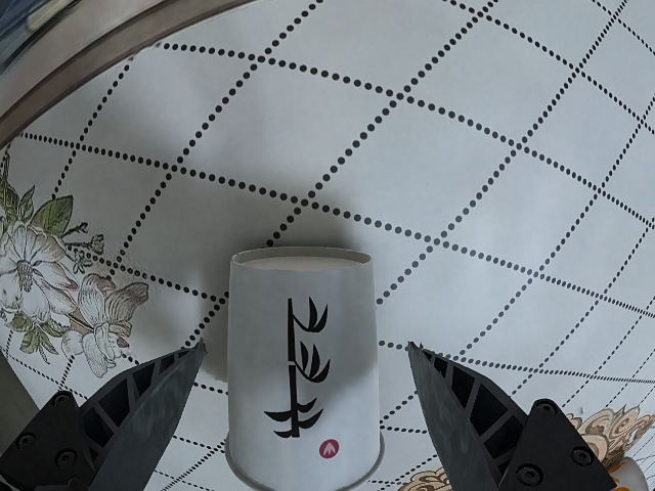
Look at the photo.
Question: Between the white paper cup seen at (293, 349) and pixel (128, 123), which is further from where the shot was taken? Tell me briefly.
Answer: For pixel (128, 123) versus the white paper cup seen at (293, 349), the deeper object is pixel (128, 123).

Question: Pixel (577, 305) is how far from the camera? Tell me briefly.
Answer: The depth of pixel (577, 305) is 160 mm.

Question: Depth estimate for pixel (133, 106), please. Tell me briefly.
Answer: Relative to the camera, pixel (133, 106) sits at a depth of 132 mm.

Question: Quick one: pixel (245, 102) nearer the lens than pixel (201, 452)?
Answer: yes

